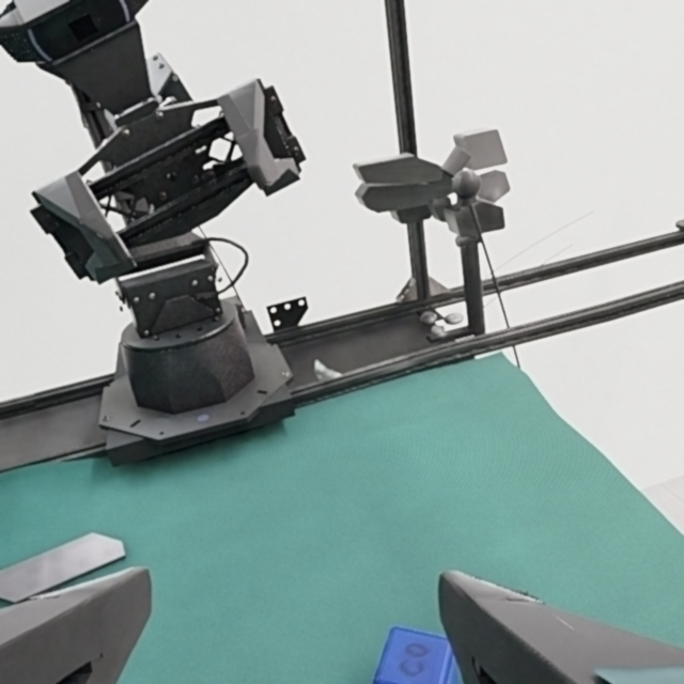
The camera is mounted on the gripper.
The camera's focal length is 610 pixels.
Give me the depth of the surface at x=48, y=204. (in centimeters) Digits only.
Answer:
31.3
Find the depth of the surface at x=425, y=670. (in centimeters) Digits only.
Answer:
33.0
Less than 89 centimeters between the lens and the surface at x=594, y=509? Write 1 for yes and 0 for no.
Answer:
1
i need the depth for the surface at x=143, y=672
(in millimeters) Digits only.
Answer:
401
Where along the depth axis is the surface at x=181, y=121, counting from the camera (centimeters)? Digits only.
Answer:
35.7
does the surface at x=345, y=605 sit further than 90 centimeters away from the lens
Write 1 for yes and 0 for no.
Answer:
0
